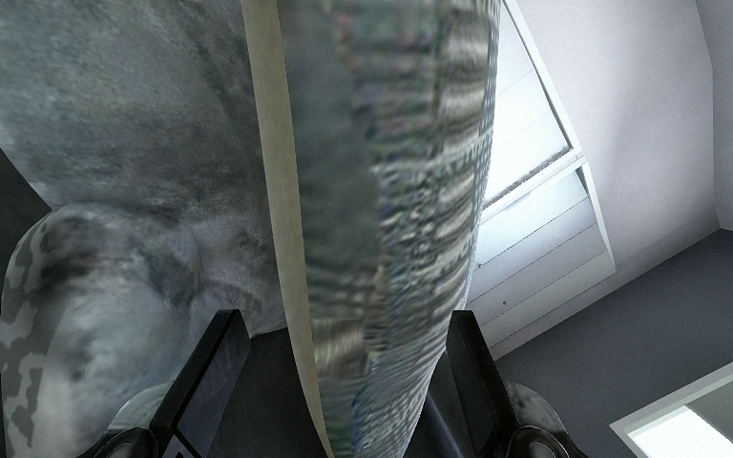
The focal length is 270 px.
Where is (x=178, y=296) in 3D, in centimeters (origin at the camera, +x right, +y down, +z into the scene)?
(-8.0, 2.9, 11.6)

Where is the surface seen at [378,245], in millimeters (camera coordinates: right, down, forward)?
(4, 5, 81)

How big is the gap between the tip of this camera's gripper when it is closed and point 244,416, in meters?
0.135

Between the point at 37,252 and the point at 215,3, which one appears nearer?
the point at 37,252

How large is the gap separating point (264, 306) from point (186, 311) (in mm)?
85

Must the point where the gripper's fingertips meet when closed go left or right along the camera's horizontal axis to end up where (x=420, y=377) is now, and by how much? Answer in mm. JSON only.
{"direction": "right", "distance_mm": 38}

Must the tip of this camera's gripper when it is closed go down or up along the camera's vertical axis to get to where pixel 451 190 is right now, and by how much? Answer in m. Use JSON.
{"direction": "up", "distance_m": 0.044}

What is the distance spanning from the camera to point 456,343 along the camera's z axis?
93 mm

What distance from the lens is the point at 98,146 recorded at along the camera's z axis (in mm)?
95

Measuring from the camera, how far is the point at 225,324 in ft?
0.299

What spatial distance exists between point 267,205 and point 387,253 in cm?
11.3

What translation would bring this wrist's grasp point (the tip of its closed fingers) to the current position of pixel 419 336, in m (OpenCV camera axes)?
(0.030, 0.013, 0.002)

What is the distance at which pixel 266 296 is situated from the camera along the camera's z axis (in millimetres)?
197

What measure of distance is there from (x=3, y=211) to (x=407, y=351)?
21.3 centimetres

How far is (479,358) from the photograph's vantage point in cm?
8.0

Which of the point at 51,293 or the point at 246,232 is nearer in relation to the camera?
the point at 51,293

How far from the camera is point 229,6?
0.138 meters

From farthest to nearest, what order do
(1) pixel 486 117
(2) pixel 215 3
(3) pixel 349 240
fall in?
(2) pixel 215 3, (1) pixel 486 117, (3) pixel 349 240

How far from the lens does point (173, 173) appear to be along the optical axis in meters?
0.116

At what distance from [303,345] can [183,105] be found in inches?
4.46

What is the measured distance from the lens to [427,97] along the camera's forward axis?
6.5 centimetres

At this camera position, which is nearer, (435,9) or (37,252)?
(435,9)

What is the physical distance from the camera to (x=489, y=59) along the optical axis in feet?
0.274

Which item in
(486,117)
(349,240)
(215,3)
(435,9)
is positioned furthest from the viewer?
(215,3)

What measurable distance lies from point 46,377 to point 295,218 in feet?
0.291

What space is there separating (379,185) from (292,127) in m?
0.025

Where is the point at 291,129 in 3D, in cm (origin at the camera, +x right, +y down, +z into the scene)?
(-1.7, -2.3, 6.1)
